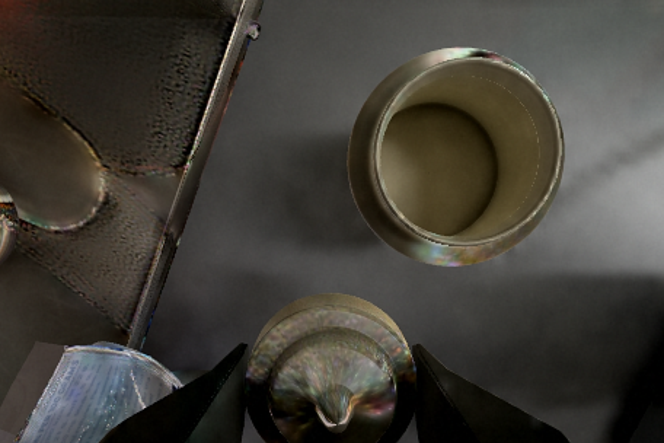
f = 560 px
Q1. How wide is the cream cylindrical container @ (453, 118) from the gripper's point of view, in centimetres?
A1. around 6.5 cm

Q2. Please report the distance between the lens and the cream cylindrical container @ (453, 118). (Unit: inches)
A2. around 10.7 in

